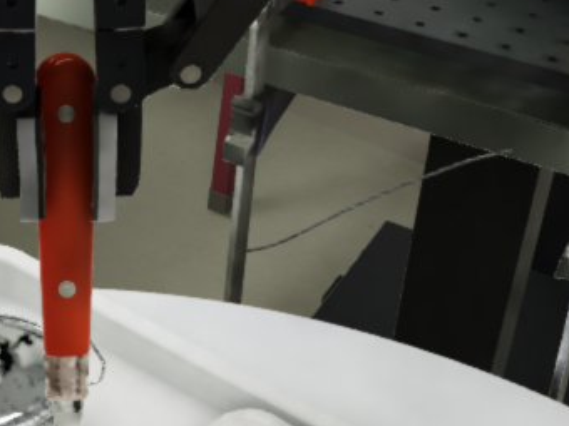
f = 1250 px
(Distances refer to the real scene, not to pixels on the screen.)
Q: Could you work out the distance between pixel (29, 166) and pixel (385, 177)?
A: Approximately 1957 millimetres
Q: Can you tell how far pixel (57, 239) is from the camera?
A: Approximately 347 millimetres
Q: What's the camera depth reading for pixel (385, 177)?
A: Approximately 2276 millimetres
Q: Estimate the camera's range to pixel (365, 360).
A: Approximately 721 millimetres
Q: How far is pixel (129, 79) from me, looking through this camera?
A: Approximately 323 millimetres
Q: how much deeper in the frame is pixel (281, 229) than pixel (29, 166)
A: Approximately 1773 millimetres
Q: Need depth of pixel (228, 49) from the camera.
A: Approximately 322 millimetres
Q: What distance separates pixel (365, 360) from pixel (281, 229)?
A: Approximately 1389 millimetres
